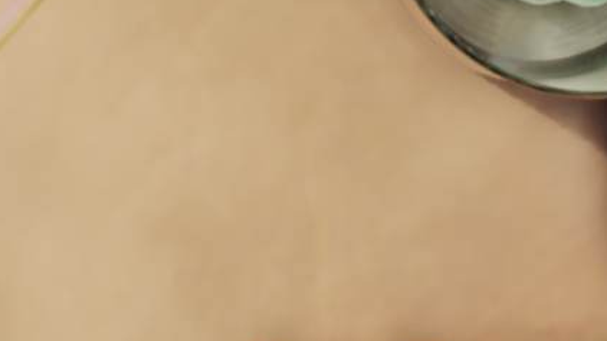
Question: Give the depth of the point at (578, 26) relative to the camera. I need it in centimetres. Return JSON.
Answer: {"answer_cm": 11.4}

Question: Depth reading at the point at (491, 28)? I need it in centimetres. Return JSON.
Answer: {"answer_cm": 11.5}

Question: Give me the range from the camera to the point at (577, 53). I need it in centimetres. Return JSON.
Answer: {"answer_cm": 11.4}

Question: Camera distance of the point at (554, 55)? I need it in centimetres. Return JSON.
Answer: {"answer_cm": 11.5}

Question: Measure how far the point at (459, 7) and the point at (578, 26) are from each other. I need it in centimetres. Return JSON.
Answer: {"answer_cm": 2.2}

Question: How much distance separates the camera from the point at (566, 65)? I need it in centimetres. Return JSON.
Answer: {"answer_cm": 11.5}

